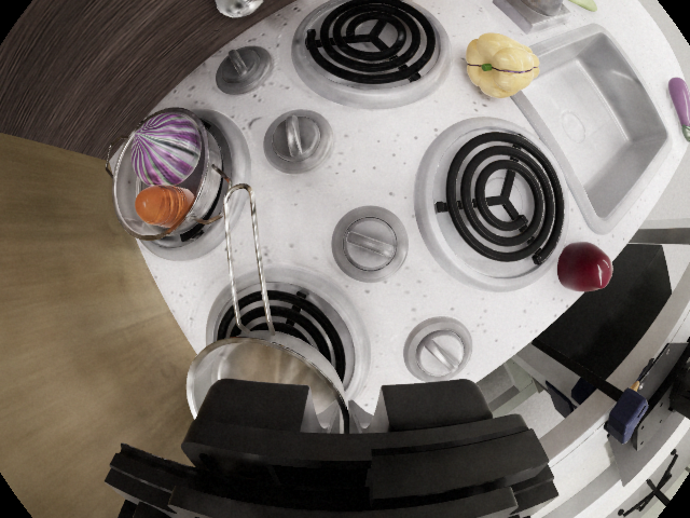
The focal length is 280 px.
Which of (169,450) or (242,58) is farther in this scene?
(242,58)

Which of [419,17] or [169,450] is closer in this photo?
[169,450]

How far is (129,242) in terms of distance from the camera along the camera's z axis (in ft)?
0.67

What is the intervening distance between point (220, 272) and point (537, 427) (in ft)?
3.71

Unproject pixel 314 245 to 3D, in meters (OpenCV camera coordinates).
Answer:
(-0.022, -0.010, 0.198)

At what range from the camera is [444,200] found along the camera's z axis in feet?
0.60

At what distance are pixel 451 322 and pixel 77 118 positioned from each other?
35.5cm

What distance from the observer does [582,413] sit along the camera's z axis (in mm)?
202

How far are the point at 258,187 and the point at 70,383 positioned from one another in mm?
188

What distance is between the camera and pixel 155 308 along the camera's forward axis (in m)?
0.20

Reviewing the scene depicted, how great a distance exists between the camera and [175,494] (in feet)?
0.08

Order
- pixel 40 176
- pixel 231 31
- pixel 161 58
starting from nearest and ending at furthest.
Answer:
pixel 40 176 < pixel 161 58 < pixel 231 31

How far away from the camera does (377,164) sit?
0.19 meters

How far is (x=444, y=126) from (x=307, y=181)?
111mm

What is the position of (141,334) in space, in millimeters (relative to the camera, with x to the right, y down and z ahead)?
(-154, 57, 168)

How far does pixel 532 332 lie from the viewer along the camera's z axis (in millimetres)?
187

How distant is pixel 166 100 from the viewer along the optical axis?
204mm
